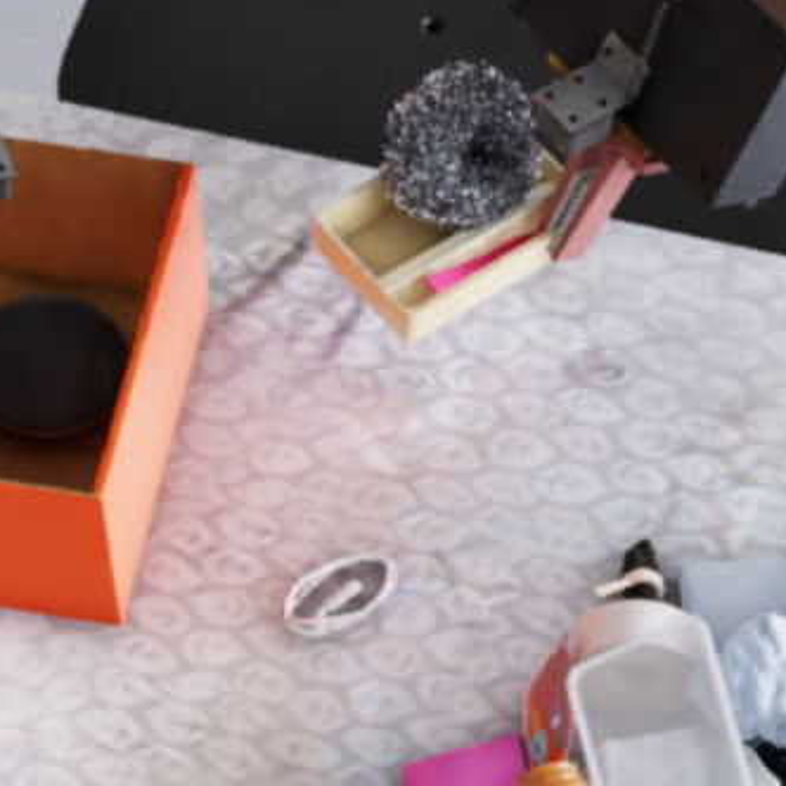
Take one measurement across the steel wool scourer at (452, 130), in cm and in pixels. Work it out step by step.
Physical size ≈ 7.1 cm
Edge pixels: (438, 71), (477, 229)
Size in the image = sqrt((477 - 438)^2 + (229 - 71)^2) = 163 px
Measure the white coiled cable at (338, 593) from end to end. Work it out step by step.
Physical size ≈ 5.7 cm
Edge pixels: (281, 613), (397, 574)
Size in the image = sqrt((397 - 281)^2 + (613 - 574)^2) = 122 px
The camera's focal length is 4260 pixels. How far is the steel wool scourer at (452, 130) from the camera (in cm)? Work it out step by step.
Depth = focal length * physical size / size in the image = 4260 * 7.1 / 163 = 185.6 cm
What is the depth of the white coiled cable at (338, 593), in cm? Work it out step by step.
Depth = focal length * physical size / size in the image = 4260 * 5.7 / 122 = 199.0 cm
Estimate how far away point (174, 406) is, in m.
1.968
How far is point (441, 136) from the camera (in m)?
1.845
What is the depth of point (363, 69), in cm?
222.8
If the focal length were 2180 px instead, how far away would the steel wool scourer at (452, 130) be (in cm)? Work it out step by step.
Depth = focal length * physical size / size in the image = 2180 * 7.1 / 163 = 95.0 cm
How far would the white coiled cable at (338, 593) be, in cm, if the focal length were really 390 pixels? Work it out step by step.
Depth = focal length * physical size / size in the image = 390 * 5.7 / 122 = 18.2 cm
